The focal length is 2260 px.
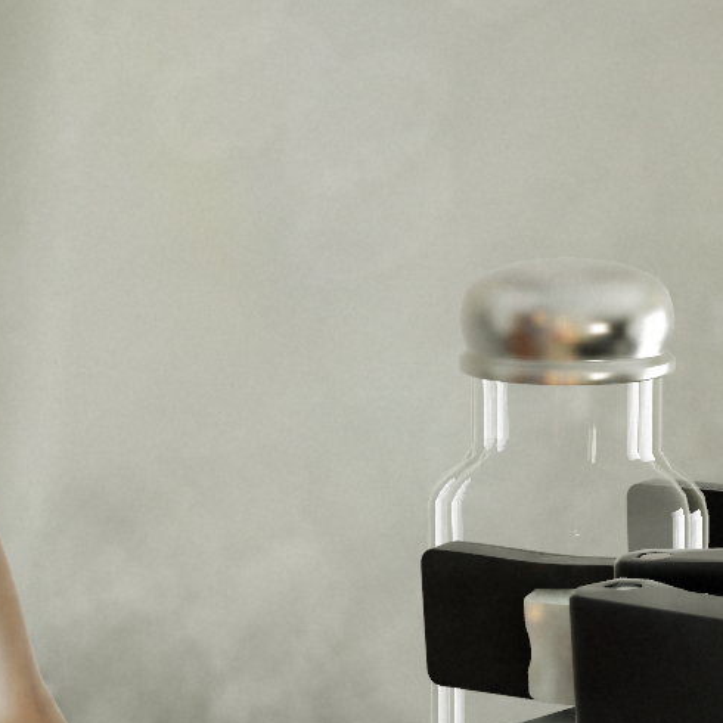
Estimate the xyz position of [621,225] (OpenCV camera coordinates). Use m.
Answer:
(0.060, -0.031, 0.519)

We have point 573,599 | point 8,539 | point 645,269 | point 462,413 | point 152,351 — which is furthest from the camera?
point 645,269

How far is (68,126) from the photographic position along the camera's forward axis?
429 mm

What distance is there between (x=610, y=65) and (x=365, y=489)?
0.497ft

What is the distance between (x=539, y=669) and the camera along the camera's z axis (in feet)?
1.072

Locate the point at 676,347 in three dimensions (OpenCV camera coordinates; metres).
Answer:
(0.072, -0.003, 0.513)

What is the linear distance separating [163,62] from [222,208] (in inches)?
1.27

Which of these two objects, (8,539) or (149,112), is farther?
(149,112)

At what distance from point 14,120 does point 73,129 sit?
11mm

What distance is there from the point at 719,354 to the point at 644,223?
0.115 feet

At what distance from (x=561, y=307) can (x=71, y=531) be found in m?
0.097

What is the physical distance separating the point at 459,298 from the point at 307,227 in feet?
0.129

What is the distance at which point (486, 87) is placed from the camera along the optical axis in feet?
1.668

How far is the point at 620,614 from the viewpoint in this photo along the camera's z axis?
29.8 cm

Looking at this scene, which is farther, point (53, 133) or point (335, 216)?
point (335, 216)

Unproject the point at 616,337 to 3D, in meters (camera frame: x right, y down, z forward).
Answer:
(0.040, -0.004, 0.356)

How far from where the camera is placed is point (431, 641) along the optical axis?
353mm

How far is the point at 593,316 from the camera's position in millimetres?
355

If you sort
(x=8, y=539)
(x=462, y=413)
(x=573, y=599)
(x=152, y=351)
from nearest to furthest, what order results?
(x=573, y=599), (x=8, y=539), (x=152, y=351), (x=462, y=413)

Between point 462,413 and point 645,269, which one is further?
point 645,269

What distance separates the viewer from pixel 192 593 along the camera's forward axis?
15.86 inches

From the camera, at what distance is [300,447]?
1.417ft

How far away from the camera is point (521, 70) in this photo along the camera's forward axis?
51.9 centimetres
